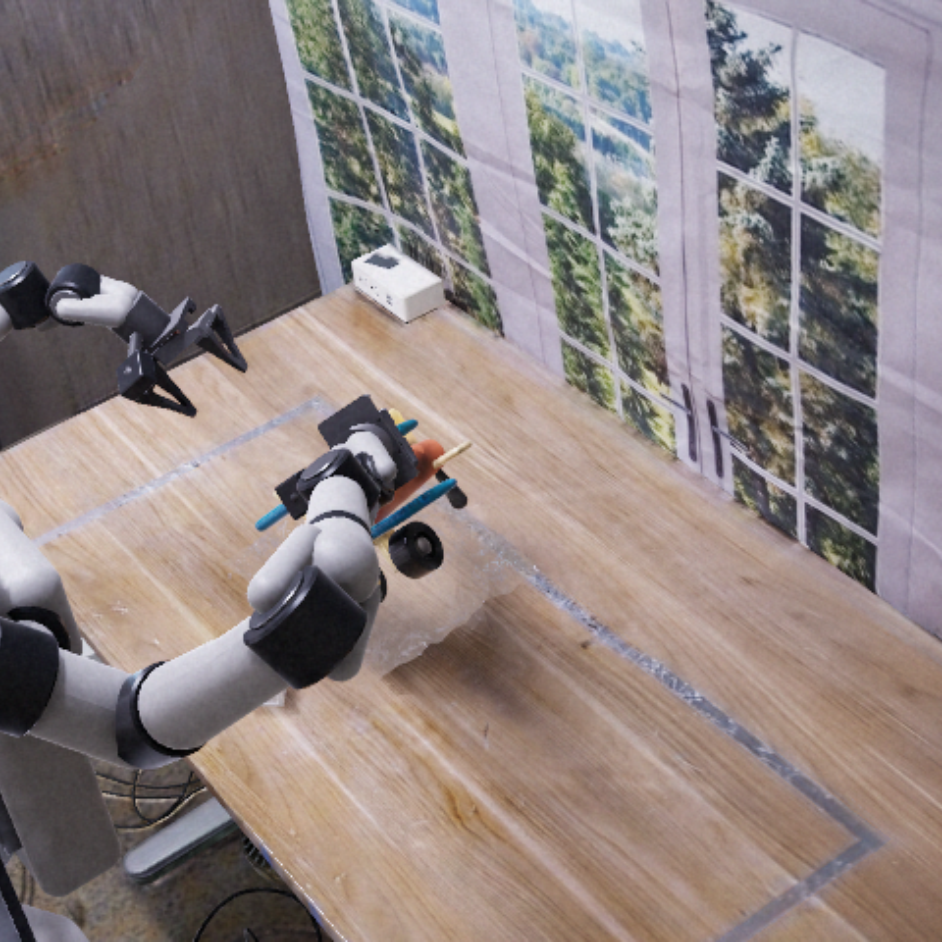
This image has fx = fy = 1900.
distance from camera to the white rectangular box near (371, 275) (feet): 9.1
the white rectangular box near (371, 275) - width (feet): 0.3
